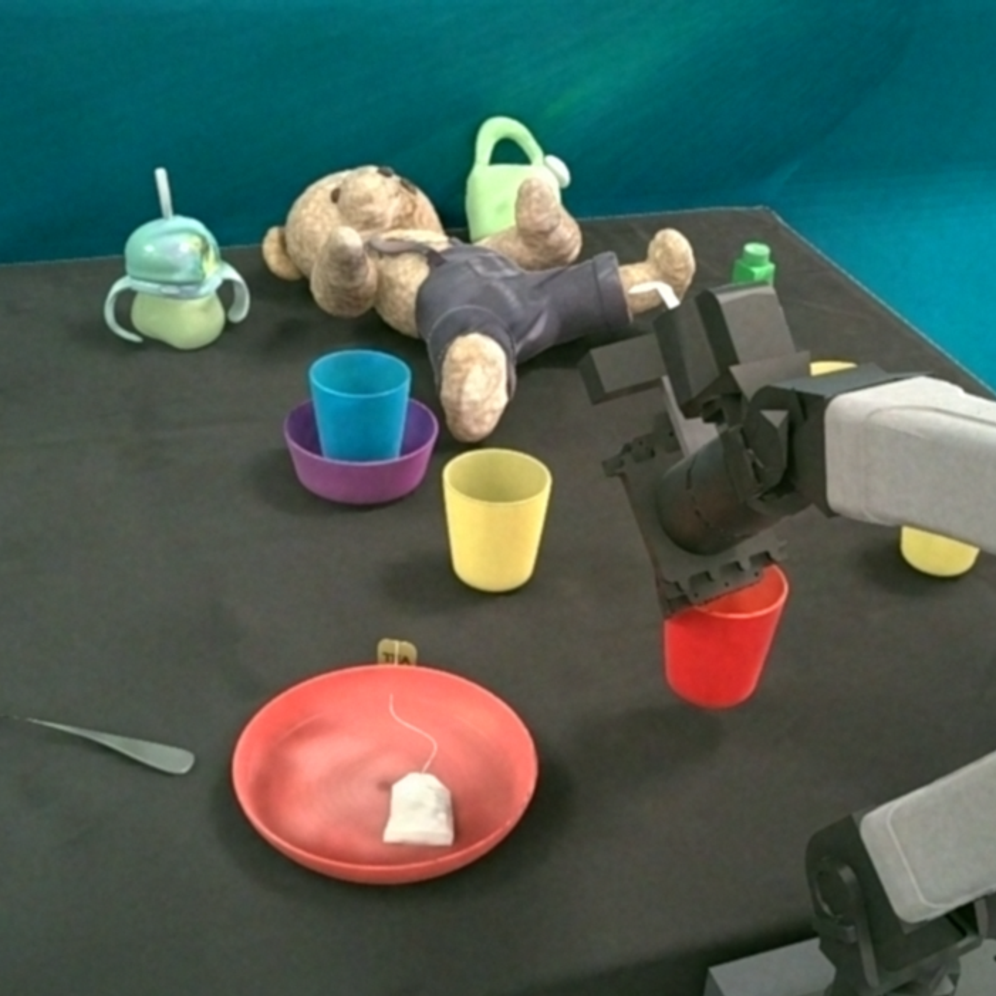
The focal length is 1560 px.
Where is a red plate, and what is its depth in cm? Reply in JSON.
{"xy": [336, 827], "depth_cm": 92.1}
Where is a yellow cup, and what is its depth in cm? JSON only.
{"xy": [506, 485], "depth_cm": 115.0}
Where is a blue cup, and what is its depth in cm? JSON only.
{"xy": [370, 409], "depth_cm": 118.5}
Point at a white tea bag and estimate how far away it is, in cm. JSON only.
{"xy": [421, 799], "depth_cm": 93.8}
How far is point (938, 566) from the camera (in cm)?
120.2
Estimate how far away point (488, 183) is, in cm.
158.9
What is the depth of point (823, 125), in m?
1.809
